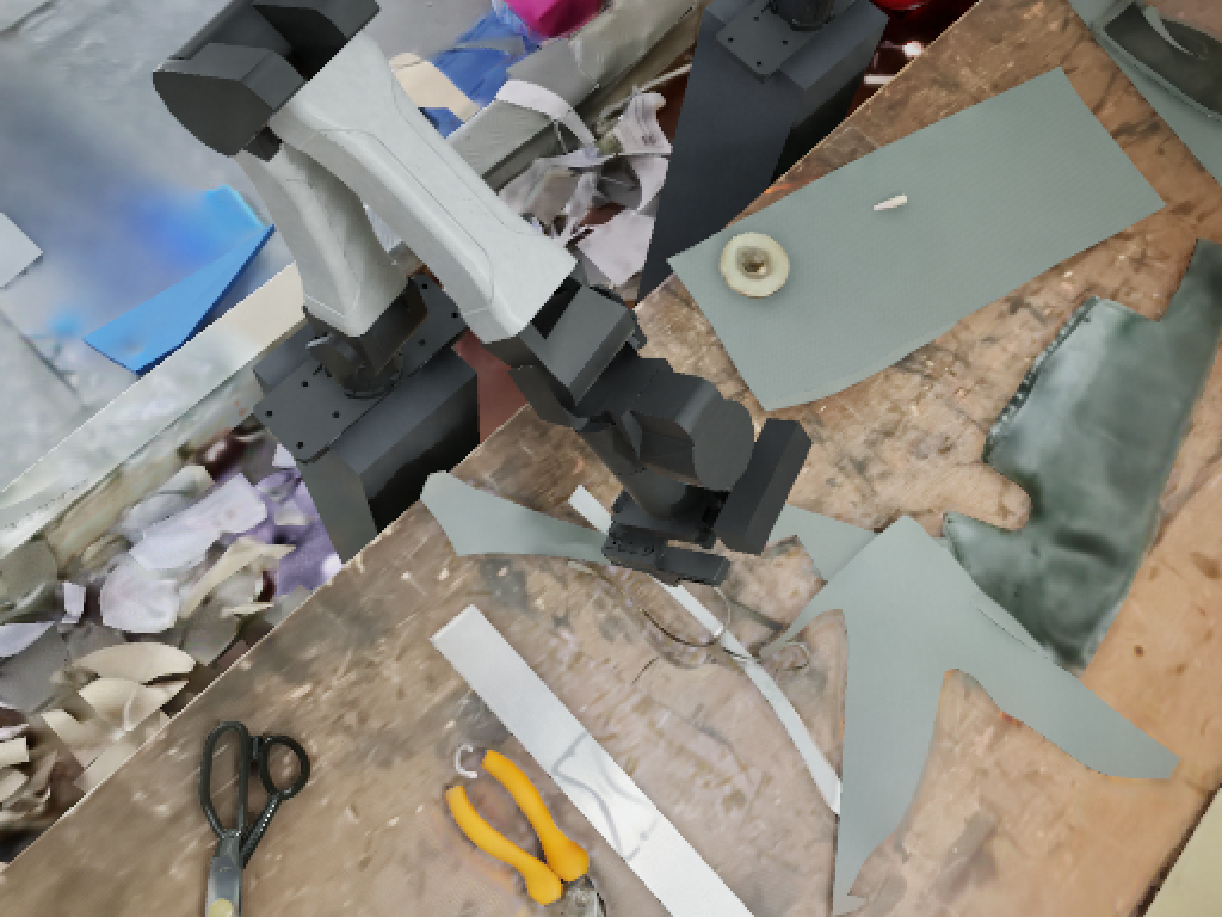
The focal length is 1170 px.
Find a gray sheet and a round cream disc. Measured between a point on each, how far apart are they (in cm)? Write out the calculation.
Gray sheet: pixel (848, 314), depth ~ 109.7 cm
Round cream disc: pixel (743, 266), depth ~ 109.6 cm
Difference in the image plane ~ 10.9 cm
Depth difference = 109.7 - 109.6 = 0.1 cm
Straight-line distance = sqrt(difference in the image plane**2 + depth difference**2) = sqrt(10.9**2 + 0.1**2) = 10.9 cm
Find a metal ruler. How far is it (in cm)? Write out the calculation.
Pixel: (624, 832)
Edges: (568, 798), (611, 759)
Size in pixels = sqrt((611 - 568)**2 + (798 - 759)**2) = 58 px
Real size ~ 4.5 cm
Distance = focal length * real size / size in pixels = 1170 * 4.5 / 58 = 90.8 cm
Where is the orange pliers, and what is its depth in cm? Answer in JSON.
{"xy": [578, 894], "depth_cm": 87.8}
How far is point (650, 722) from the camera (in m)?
0.949
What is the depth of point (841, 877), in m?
0.912
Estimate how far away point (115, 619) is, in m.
1.695
